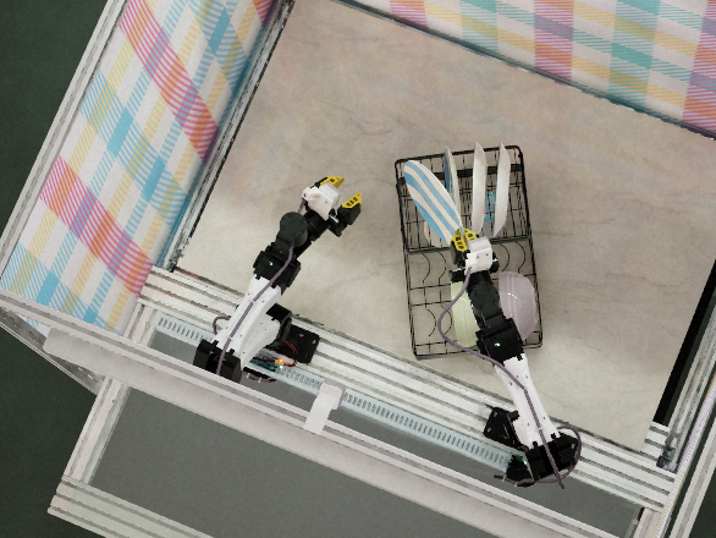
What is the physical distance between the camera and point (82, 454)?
461.2cm

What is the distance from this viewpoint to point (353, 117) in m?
4.72

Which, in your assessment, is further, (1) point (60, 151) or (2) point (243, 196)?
(2) point (243, 196)

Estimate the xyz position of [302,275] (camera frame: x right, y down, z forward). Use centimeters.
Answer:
(-12.4, 1.5, 465.1)

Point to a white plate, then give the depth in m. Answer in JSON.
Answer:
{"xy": [479, 208], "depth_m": 4.268}

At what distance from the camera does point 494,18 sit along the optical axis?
451.5 centimetres

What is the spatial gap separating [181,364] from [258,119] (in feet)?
4.04

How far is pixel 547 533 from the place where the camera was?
353.3cm

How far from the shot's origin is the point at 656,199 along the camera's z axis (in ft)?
15.14

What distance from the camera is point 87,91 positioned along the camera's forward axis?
149.98 inches

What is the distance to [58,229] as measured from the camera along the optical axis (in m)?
3.94

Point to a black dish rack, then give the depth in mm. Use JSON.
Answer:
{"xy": [419, 357], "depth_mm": 4534}

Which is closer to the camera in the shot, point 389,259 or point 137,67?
point 137,67

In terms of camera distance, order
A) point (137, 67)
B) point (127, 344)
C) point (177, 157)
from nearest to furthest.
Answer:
point (127, 344) < point (137, 67) < point (177, 157)

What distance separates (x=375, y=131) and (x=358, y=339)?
0.47 meters

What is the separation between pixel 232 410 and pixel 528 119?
134.5cm

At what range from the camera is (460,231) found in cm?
418.2

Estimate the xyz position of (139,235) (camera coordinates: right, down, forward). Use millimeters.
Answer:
(-471, -73, 4491)

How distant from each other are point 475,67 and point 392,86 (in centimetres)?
19.2
